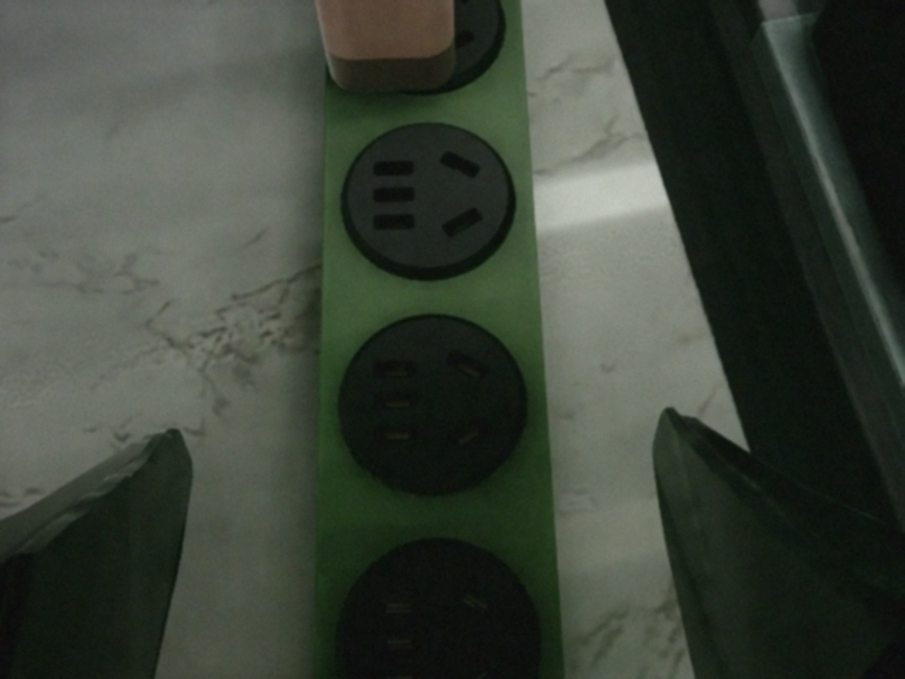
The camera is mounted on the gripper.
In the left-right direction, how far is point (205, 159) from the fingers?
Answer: left: 53mm
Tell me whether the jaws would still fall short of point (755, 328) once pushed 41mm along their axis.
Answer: yes
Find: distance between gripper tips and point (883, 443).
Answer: 130mm
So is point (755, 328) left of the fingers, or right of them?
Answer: right
